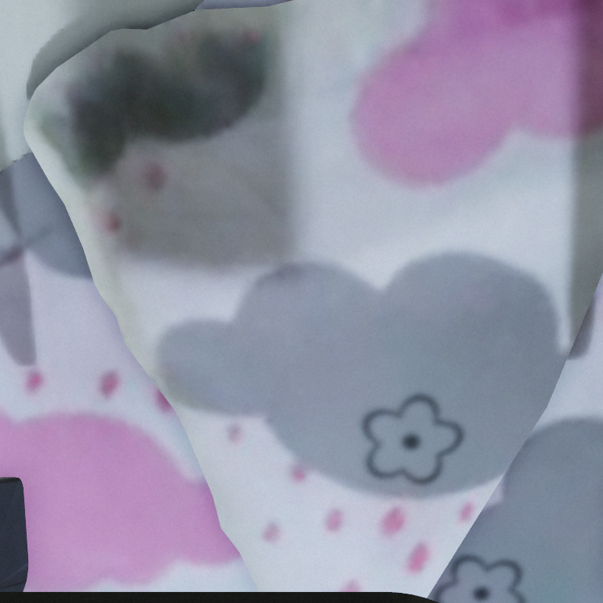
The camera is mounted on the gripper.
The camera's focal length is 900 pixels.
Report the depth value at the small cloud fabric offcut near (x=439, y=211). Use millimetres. 123
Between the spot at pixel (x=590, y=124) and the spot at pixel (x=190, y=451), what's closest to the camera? spot at pixel (x=590, y=124)
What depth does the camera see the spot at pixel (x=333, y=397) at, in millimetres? 132
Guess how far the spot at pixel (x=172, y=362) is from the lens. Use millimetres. 132
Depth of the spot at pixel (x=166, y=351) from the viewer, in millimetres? 132
